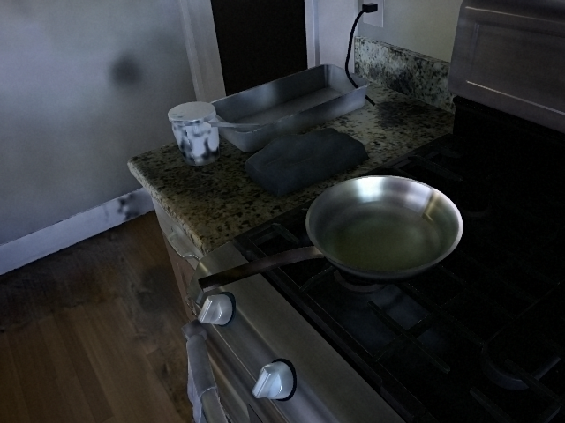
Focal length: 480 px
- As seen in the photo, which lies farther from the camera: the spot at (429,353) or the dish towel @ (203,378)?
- The dish towel @ (203,378).
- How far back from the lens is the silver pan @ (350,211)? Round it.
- Approx. 74 centimeters.
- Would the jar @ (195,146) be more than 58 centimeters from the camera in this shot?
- Yep.
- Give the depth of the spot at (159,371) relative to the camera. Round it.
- Approx. 167 centimeters.
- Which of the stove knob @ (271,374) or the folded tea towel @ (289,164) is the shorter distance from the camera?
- The stove knob.
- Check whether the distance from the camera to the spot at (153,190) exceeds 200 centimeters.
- Nope.
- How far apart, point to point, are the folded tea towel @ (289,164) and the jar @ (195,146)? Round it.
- Approx. 19 centimeters.
